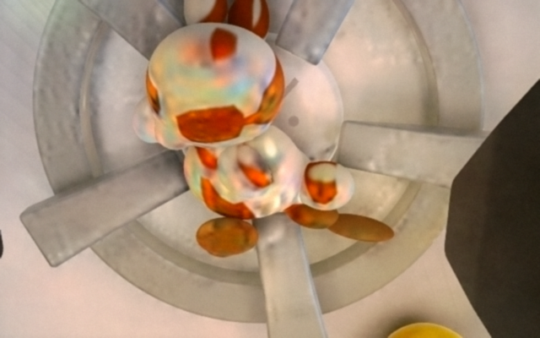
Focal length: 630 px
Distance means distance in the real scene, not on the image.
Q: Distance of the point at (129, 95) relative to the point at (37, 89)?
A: The distance separating the point at (37, 89) and the point at (129, 95) is roughly 26 mm.
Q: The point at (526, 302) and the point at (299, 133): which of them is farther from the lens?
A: Comparing how far the point at (526, 302) and the point at (299, 133) are from the camera, the farther is the point at (299, 133).
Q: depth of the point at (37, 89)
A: The point at (37, 89) appears at a camera distance of 179 mm.
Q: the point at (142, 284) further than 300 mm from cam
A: nope
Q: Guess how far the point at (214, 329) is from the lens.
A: In this image, the depth of the point at (214, 329) is roughly 212 mm.
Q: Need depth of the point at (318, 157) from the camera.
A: The distance from the camera to the point at (318, 157) is 184 mm.
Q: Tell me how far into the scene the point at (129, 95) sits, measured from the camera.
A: In camera coordinates, the point at (129, 95) has a depth of 188 mm.
